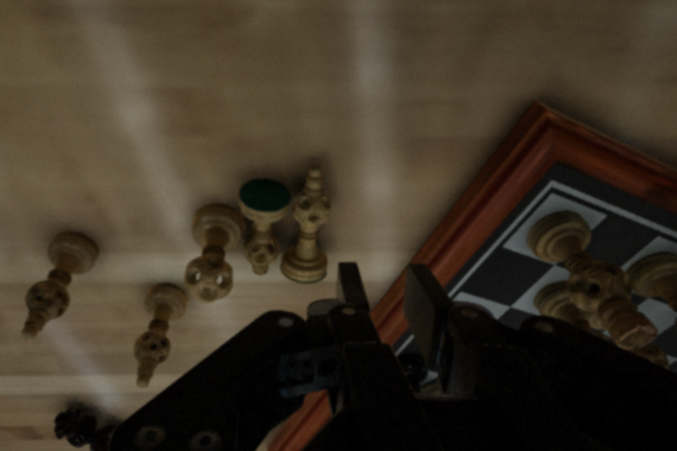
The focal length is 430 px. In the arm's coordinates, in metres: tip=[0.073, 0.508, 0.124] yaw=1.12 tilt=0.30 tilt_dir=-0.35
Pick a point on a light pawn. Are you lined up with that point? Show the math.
Light pawn: pixel (65, 260)
Where the gripper would land: (350, 170)
Error right in the image ≈ -0.164 m
Error up in the image ≈ -0.049 m
Image right, in the arm's axes = (cos(yaw), sin(yaw)) = (cos(1.12), sin(1.12)) = (0.436, 0.900)
Image up, in the arm's axes = (-sin(yaw), cos(yaw)) = (-0.900, 0.436)
Move = error right × image right + error up × image up = -0.164 × (0.436, 0.900) + (-0.049) × (-0.900, 0.436) = (-0.027, -0.169) m
New position = tip + move = (0.073, 0.508) + (-0.027, -0.169) = (0.046, 0.339) m
Length of the move = √((-0.027)² + (-0.169)²) = 0.171 m
Lined up (within 0.02 m)? 0.171 ≥ 0.02, so no
